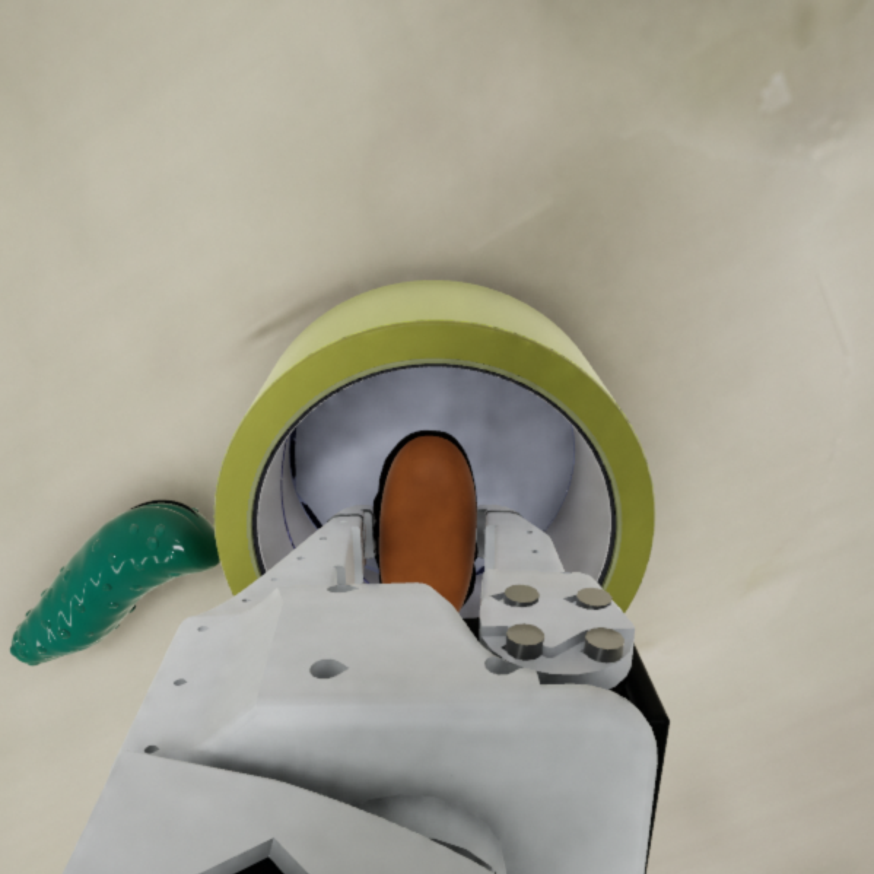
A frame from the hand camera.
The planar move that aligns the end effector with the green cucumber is 3 in left and 1 in down.
